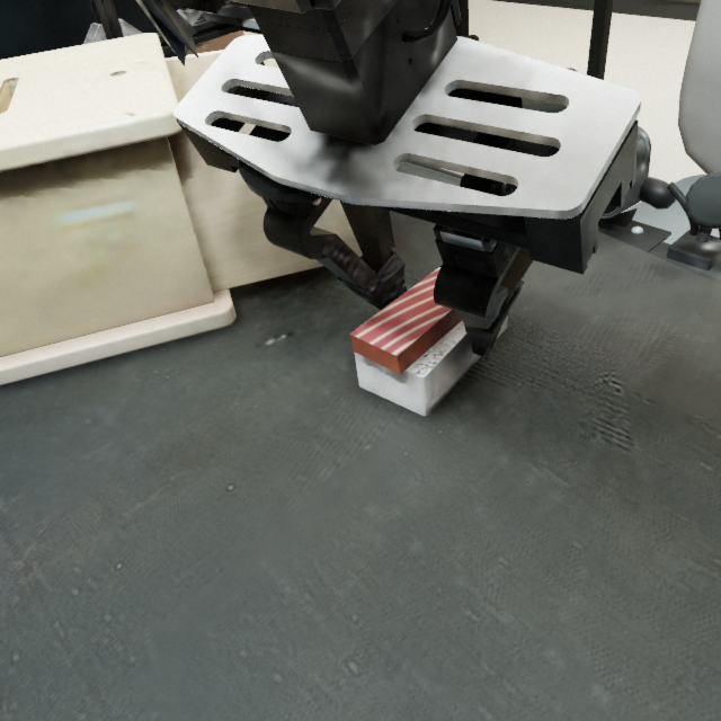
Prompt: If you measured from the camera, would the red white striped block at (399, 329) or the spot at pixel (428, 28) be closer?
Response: The nearer to the camera, of the red white striped block at (399, 329) and the spot at pixel (428, 28), is the spot at pixel (428, 28).

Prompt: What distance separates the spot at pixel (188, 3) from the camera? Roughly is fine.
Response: The camera is separated from the spot at pixel (188, 3) by 15 centimeters.

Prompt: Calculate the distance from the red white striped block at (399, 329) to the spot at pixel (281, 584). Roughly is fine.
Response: A straight line from the red white striped block at (399, 329) to the spot at pixel (281, 584) would be 11 centimeters long.

